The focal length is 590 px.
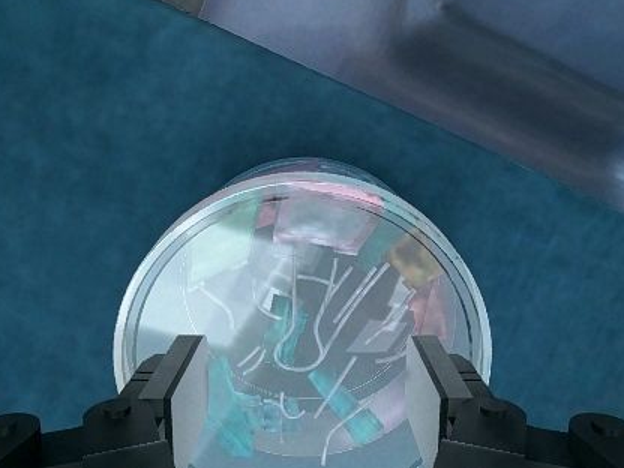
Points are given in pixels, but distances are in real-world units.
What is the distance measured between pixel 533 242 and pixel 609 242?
3.0 centimetres

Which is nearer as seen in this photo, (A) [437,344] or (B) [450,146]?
(A) [437,344]

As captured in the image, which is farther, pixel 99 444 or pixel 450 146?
pixel 450 146

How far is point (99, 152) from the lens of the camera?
219 mm

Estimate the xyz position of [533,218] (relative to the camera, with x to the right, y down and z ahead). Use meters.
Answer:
(0.085, -0.006, 0.224)

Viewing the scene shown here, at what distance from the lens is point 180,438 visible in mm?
124

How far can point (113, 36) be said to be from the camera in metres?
0.210

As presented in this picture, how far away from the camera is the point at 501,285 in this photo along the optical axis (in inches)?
9.04

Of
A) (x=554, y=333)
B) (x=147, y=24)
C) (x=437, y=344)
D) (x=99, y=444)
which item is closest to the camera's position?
(x=99, y=444)

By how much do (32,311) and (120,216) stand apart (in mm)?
53

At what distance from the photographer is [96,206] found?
22.3 cm

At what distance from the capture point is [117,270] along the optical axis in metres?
0.228

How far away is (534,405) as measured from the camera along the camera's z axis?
240 millimetres

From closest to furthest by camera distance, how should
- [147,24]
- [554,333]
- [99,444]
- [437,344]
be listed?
[99,444] < [437,344] < [147,24] < [554,333]

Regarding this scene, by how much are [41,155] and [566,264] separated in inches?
8.06

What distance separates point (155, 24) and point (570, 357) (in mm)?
205

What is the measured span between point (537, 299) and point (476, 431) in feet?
0.470

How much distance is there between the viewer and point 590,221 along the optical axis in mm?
225

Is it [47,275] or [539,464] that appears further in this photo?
[47,275]

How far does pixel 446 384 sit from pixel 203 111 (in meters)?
0.139

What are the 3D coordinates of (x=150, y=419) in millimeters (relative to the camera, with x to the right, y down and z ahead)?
(-29, 33, 105)

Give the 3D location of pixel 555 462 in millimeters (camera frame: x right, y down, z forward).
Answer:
(42, 39, 101)

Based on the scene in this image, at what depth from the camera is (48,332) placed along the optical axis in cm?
23.3
